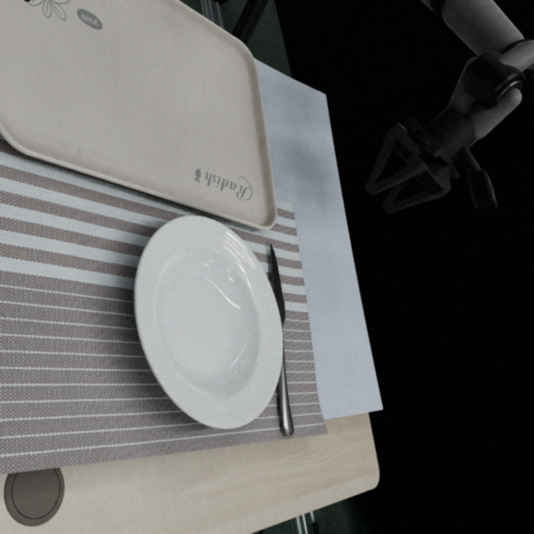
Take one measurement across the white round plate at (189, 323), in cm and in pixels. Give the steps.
True span ≈ 20.8 cm
Edge pixels: (174, 219), (242, 425)
Span in the image = √((242 − 174)² + (425 − 219)²) = 217 px
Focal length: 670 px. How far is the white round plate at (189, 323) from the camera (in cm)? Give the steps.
Depth = focal length × true span / span in the image = 670 × 20.8 / 217 = 64.2 cm
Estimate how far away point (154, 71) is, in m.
0.724
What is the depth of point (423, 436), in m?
1.906
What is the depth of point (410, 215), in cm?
207.6
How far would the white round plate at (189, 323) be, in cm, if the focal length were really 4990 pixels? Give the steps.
Depth = focal length × true span / span in the image = 4990 × 20.8 / 217 = 478.3 cm
